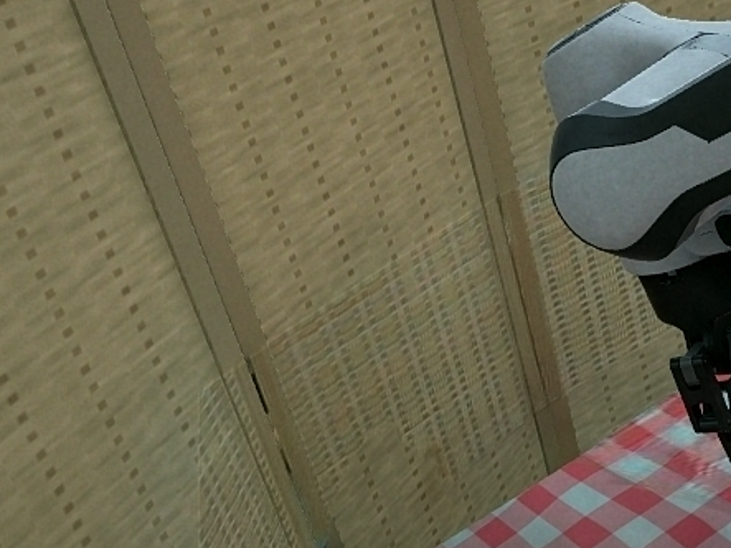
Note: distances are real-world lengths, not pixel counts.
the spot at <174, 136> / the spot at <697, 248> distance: 42cm
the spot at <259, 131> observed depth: 88cm
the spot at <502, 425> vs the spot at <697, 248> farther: The spot at <502, 425>
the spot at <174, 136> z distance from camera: 81cm
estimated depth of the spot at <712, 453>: 96cm
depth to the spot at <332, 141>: 95cm
